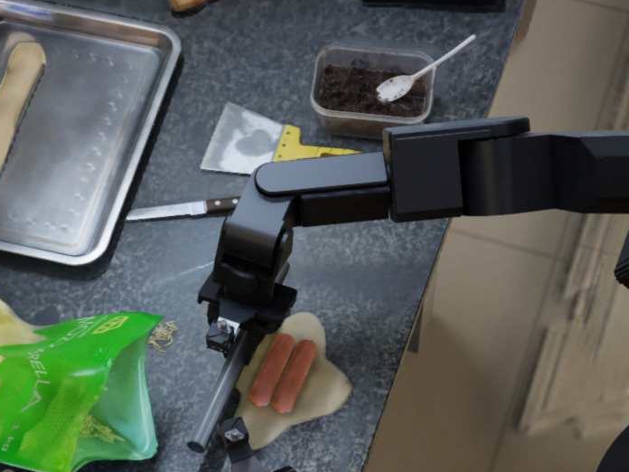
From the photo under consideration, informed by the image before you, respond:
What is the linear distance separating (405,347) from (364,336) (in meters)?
0.051

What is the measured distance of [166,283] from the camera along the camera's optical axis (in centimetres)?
243.1

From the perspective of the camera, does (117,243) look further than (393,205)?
Yes

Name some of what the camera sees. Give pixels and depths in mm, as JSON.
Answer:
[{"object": "white plastic spoon", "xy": [397, 88], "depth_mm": 2565}, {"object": "green bag", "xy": [30, 401], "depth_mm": 2194}, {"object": "long grey cylinder", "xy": [236, 353], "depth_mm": 2306}]

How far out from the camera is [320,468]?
228.7 centimetres

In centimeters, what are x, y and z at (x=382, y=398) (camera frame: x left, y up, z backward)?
(-8.1, -19.4, -234.2)

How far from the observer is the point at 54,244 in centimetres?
245.9

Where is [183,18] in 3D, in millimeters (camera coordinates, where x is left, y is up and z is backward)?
(178, 296, -2677)

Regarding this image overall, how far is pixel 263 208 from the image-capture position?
2199 mm

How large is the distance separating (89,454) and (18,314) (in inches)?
10.17

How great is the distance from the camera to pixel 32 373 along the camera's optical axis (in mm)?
2189

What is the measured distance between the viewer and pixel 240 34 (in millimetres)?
2661

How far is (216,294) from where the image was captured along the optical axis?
2.250 meters

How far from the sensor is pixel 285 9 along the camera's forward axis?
2688mm

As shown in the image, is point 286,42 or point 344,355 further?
point 286,42

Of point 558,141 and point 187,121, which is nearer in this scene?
point 558,141

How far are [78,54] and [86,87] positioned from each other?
5.8 cm

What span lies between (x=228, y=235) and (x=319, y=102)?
0.402 meters
